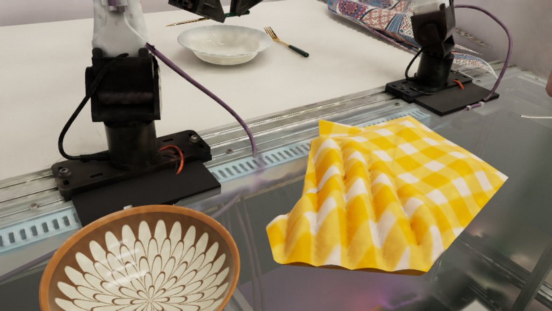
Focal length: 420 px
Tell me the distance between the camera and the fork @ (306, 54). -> 38.5 inches
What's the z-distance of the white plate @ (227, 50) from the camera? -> 38.7 inches
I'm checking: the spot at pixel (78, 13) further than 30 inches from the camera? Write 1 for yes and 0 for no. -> 1
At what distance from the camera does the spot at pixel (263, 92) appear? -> 31.8 inches
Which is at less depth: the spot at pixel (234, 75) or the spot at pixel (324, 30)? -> The spot at pixel (234, 75)
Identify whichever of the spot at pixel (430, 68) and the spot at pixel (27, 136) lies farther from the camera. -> The spot at pixel (430, 68)
